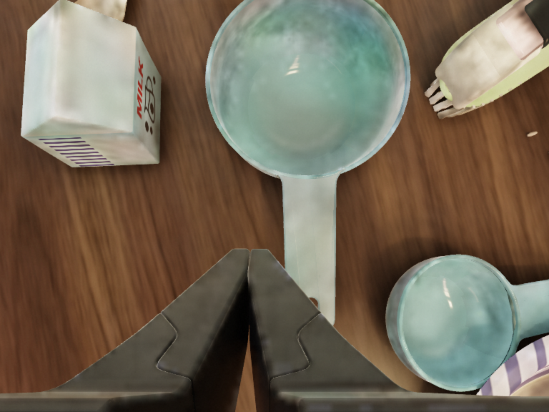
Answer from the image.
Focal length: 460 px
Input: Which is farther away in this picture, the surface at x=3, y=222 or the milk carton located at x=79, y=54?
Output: the surface at x=3, y=222
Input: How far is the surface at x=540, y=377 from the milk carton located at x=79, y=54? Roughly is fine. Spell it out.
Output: twenty-six centimetres
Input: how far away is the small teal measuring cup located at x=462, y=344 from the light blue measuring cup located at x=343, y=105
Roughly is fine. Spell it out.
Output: fourteen centimetres
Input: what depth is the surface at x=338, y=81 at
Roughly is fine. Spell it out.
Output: twenty-five centimetres
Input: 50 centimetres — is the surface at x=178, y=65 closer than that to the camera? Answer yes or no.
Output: yes
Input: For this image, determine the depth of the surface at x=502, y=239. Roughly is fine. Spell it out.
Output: twenty-five centimetres
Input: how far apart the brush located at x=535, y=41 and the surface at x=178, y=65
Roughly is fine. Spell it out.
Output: eighteen centimetres
